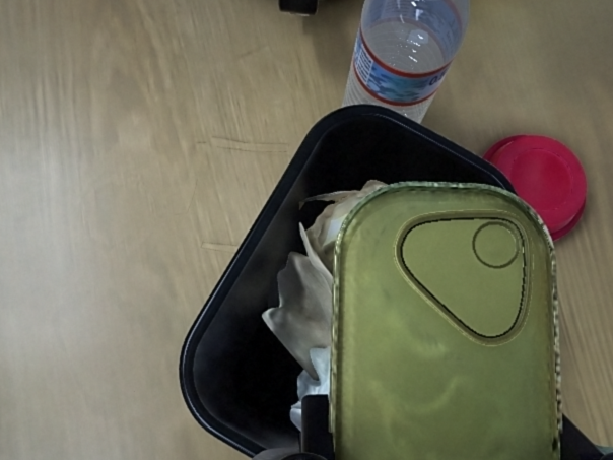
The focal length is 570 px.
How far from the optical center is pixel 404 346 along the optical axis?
0.14m

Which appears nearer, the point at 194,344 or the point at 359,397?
the point at 359,397

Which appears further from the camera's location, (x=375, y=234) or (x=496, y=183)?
(x=496, y=183)

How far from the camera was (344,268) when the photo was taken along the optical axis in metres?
0.14

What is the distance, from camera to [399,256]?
0.14 m

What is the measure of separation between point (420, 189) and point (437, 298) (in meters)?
0.03

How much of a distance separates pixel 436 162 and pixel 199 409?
0.18 m

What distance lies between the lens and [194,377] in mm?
272

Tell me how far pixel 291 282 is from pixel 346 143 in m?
0.09

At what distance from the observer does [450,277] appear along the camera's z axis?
14.3cm

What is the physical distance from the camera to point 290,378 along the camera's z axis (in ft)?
1.41

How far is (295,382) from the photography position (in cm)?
42.8

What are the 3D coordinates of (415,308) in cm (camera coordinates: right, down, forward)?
(2.8, 2.0, 14.2)

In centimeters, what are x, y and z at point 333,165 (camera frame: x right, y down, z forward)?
(1.7, -4.0, 36.2)

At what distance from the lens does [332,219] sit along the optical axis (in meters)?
0.31

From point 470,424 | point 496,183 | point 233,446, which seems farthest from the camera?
point 496,183

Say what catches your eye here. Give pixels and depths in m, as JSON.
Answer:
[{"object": "clear water bottle", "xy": [416, 55], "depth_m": 0.338}]

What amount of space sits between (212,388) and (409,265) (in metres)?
0.21
